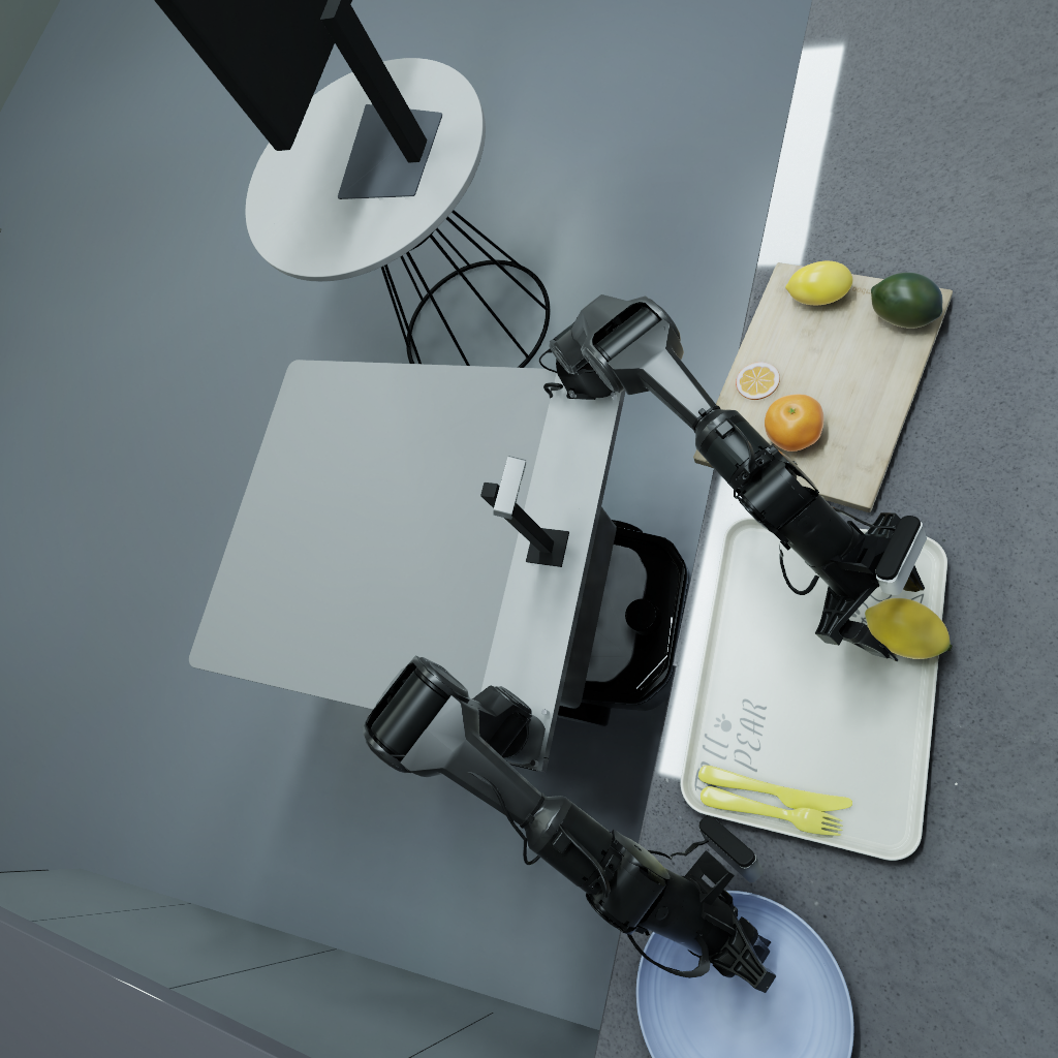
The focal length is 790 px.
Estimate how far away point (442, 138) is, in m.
1.685
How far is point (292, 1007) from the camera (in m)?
1.393
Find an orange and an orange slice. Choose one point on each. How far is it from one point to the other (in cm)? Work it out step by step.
Orange: pixel (795, 428), depth ≈ 98.2 cm
Orange slice: pixel (752, 380), depth ≈ 107.7 cm
Offset across the image ≈ 8.1 cm
Depth offset = 107.7 - 98.2 = 9.5 cm
Total distance = √(offset across the image² + depth offset²) = √(8.1² + 9.5²) = 12.5 cm
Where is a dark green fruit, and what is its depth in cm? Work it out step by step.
Location: (904, 302)
Edge pixels: (907, 272), (907, 328)
Size in pixels = 328 - 272 = 56 px
Physical size ≈ 6.8 cm
Distance from the camera = focal length × physical size / size in pixels = 790 × 6.8 / 56 = 95.9 cm
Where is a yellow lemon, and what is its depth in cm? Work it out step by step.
Location: (905, 629)
Edge pixels: (897, 598), (917, 659)
Size in pixels = √((917 - 897)² + (659 - 598)²) = 64 px
Physical size ≈ 7.0 cm
Distance from the camera = focal length × physical size / size in pixels = 790 × 7.0 / 64 = 86.4 cm
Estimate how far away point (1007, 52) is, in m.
1.141
